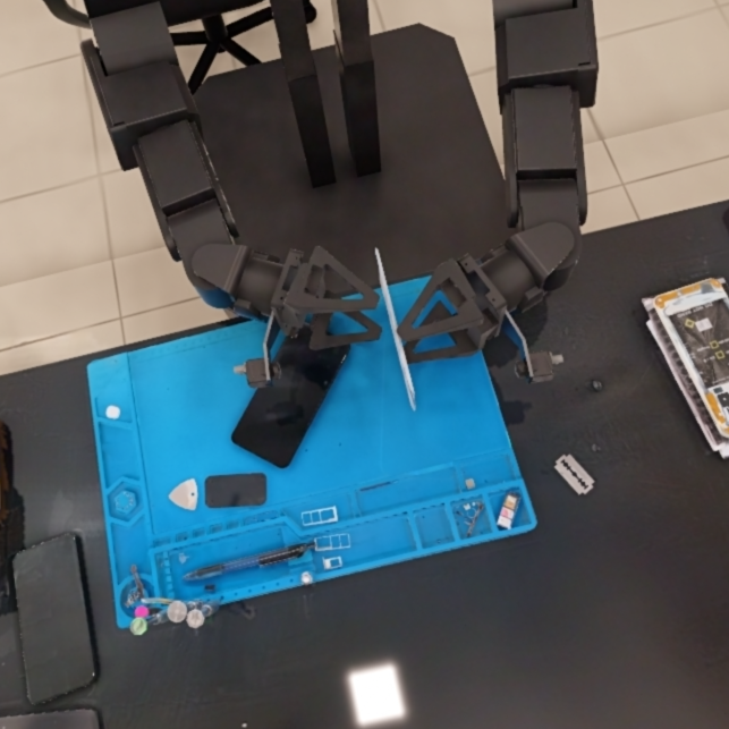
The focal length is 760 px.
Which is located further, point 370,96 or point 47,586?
point 370,96

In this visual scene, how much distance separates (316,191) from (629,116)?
809 millimetres

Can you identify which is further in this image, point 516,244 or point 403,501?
point 403,501

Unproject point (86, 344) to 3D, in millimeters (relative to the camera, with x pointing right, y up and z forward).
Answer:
(-642, 48, 1721)

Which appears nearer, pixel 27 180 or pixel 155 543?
pixel 155 543

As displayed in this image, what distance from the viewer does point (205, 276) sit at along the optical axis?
77.2 centimetres

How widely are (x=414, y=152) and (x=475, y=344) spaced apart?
833mm

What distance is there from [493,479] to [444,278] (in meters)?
0.237

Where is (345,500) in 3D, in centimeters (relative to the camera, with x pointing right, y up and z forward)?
(-2.2, -14.6, 84.3)

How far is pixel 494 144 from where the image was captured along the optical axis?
5.941 feet

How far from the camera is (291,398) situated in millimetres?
869

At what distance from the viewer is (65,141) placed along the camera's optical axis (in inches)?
74.19

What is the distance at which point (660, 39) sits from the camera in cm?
186.8

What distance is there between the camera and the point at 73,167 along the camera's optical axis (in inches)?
73.25

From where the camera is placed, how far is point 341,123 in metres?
1.575

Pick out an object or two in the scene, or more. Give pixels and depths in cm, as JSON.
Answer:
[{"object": "blue silicone repair mat", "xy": [367, 416], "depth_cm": 86.7}, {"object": "black smartphone", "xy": [56, 559], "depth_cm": 83.3}]

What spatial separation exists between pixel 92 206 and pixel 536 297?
54.51 inches

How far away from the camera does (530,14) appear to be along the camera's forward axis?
2.745 feet
